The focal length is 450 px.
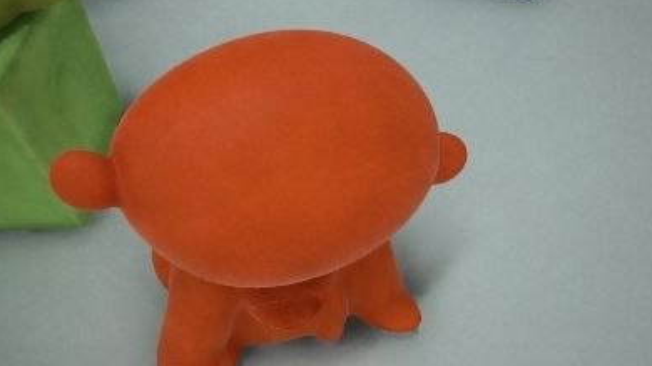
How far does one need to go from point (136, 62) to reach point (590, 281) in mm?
174

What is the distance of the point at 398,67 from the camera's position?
0.064 m

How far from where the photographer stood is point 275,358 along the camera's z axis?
0.357 feet

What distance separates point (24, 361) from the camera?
104 mm

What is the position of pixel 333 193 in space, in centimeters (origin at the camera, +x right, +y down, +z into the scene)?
(0.1, 0.1, 5.5)

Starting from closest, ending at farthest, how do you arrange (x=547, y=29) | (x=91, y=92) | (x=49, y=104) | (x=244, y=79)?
(x=244, y=79) → (x=49, y=104) → (x=91, y=92) → (x=547, y=29)

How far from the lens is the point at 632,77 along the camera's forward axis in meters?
0.182

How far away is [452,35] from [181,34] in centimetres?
11.7

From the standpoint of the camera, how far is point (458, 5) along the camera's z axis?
0.212m

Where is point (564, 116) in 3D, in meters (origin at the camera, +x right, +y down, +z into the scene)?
(0.084, -0.024, 0.167)

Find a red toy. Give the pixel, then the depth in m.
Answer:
(233, 151), 0.051 m

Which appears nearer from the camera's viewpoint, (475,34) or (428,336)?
(428,336)

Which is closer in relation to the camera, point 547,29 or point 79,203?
point 79,203

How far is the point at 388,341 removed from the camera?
113 mm

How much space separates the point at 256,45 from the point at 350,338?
0.081 meters

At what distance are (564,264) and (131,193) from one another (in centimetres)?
11.8

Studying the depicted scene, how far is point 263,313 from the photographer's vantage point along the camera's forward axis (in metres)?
0.090

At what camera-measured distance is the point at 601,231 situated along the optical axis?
13.7 centimetres
